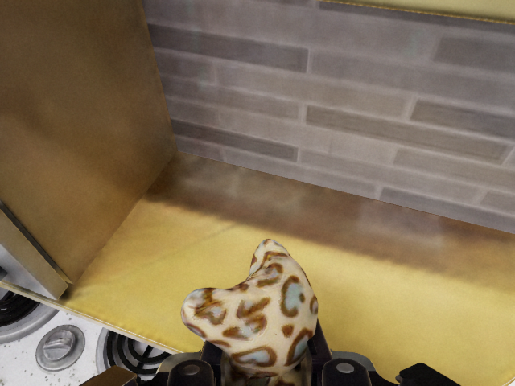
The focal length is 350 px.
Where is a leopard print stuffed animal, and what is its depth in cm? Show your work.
Location: (264, 354)
Opposite edges: (224, 351), (313, 292)
Apparent size = sqrt((313 - 224)^2 + (351 - 292)^2) = 107 px
Real size ≈ 3.4 cm
Distance from the camera = focal length * real size / apparent size = 350 * 3.4 / 107 = 11.1 cm
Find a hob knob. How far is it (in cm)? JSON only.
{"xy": [51, 351], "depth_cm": 40.0}
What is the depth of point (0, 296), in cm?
45.0
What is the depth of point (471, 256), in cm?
20.9
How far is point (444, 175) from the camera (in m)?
0.208
